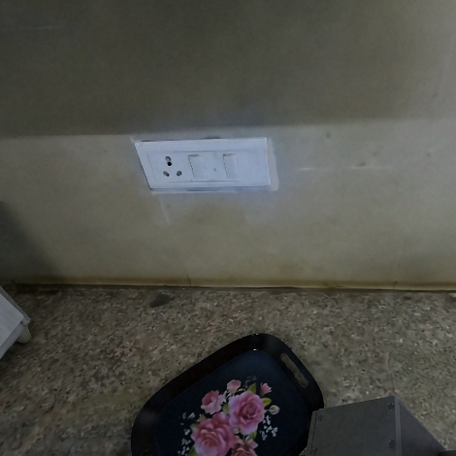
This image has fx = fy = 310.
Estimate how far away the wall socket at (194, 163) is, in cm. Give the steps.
Actual span ~ 21.3 cm
Edges: (142, 166), (268, 160)
Span in the image = sqrt((268 - 142)**2 + (166 - 160)**2) = 126 px
Depth = focal length * actual span / span in the image = 310 * 21.3 / 126 = 52.4 cm
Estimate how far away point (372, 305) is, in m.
0.649
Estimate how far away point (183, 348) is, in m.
0.604
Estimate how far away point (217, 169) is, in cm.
51.8
